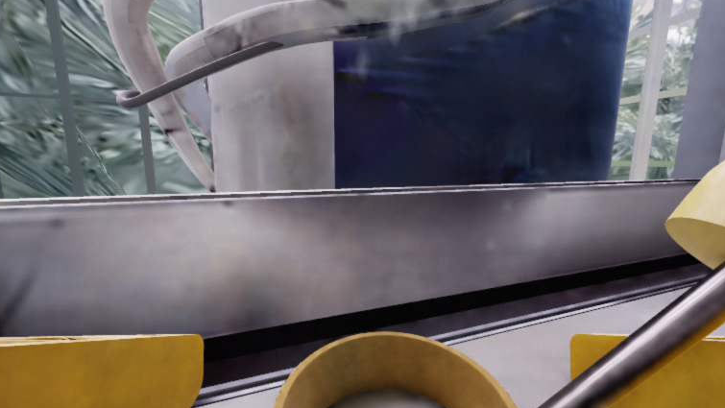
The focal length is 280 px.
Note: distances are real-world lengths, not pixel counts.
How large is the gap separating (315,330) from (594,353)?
5.31 inches

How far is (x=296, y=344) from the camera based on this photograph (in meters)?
0.163

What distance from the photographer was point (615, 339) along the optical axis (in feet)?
0.200

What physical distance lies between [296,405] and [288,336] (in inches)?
2.99

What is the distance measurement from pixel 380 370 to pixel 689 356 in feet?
0.298

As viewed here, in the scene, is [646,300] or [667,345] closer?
[667,345]

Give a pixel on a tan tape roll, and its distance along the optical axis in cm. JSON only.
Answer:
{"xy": [399, 350], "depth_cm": 11.2}

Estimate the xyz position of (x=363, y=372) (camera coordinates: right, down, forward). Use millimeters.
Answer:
(0, 67, 112)

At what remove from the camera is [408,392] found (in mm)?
114

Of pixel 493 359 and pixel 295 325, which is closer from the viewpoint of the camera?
pixel 493 359

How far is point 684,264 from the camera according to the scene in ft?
0.952

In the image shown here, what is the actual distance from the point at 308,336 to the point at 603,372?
0.149 metres

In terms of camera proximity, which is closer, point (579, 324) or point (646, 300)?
point (579, 324)

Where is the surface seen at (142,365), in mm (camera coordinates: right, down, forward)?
(-42, 31, 54)

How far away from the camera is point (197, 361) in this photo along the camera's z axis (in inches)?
2.78

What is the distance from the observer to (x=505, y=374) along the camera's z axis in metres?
0.124

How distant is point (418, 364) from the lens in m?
0.110

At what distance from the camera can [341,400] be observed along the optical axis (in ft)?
0.361
